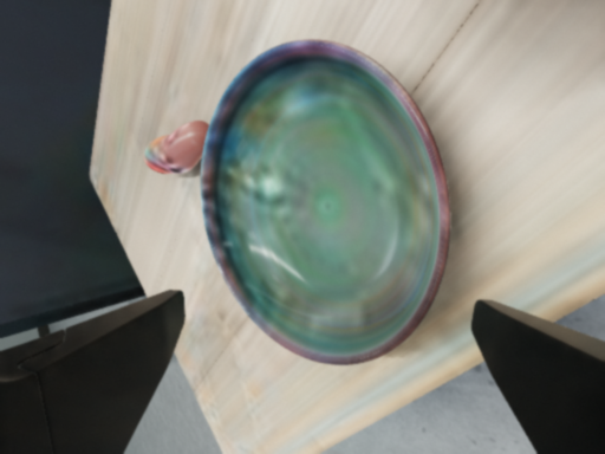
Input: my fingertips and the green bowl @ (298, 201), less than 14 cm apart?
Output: No.
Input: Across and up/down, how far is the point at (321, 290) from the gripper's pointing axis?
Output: 0.5 cm right, 6.7 cm down.
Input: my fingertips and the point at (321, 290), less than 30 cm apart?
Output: Yes.
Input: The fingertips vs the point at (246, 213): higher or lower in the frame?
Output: Lower.
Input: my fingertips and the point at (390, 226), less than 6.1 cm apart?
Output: No.
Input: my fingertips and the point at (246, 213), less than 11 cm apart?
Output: No.
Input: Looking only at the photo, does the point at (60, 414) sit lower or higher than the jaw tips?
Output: Lower.
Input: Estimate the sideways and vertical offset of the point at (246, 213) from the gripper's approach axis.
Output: 6.0 cm left, 1.8 cm down.
